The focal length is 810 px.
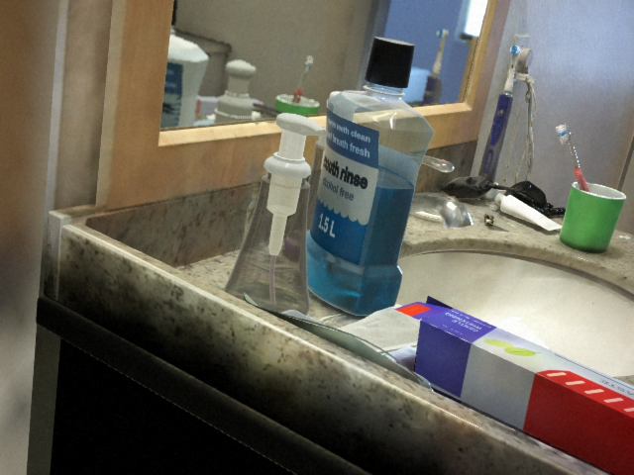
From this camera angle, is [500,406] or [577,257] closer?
[500,406]

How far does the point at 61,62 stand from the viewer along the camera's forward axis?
67.1 centimetres

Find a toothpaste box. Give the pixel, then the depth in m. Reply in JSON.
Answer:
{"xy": [478, 379], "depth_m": 0.569}

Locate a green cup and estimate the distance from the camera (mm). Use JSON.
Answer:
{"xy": [591, 208], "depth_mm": 1137}

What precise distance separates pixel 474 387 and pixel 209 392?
20.2 cm

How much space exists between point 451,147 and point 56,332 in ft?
2.599

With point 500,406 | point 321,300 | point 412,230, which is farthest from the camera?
point 412,230

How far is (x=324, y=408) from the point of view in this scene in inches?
22.57

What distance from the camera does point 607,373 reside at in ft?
3.393

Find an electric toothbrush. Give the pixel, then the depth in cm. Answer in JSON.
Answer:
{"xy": [491, 166], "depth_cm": 133.7}

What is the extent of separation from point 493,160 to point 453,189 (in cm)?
8.8

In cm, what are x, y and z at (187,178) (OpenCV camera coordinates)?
(-13.0, -5.9, 81.6)

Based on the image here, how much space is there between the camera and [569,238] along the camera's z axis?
3.831ft

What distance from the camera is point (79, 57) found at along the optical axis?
68.4 centimetres

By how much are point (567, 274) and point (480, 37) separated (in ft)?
1.362

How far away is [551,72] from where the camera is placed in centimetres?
167.5

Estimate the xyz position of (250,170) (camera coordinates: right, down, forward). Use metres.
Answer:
(-0.074, -0.074, 0.898)

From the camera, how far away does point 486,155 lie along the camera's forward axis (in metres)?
1.337

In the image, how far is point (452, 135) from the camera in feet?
4.324

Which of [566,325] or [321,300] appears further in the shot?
[566,325]

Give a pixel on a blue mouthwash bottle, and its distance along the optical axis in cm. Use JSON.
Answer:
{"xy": [362, 198], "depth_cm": 78.4}
